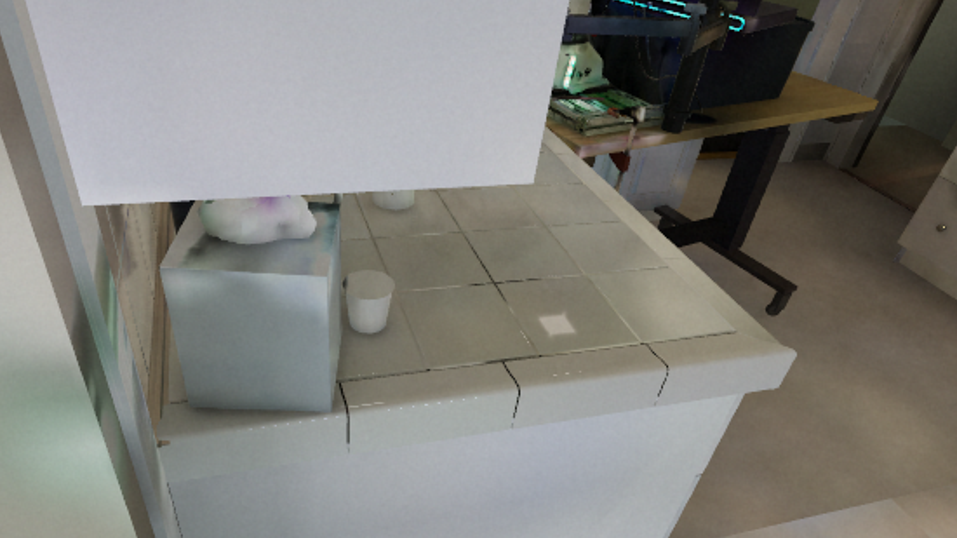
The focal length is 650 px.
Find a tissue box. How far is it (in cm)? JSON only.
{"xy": [286, 289], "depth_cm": 46.5}
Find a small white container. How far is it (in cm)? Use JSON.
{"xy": [361, 309], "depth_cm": 61.1}
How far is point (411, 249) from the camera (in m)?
0.76
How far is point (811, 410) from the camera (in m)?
2.00
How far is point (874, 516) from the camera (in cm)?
169.1
